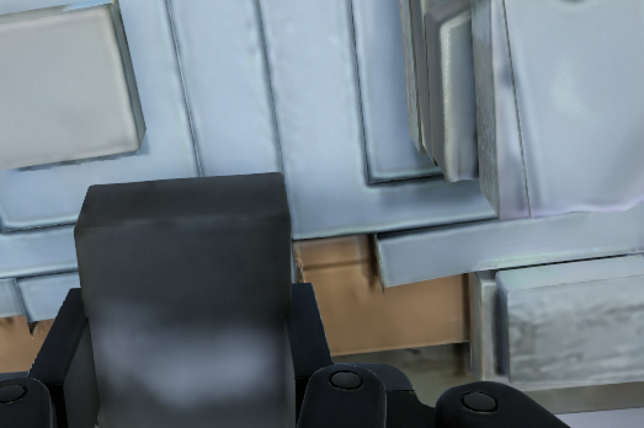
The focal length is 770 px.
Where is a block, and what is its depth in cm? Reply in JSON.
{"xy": [161, 281], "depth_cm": 14.3}
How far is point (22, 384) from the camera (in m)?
0.120
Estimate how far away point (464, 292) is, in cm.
31.3
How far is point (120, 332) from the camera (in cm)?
14.8
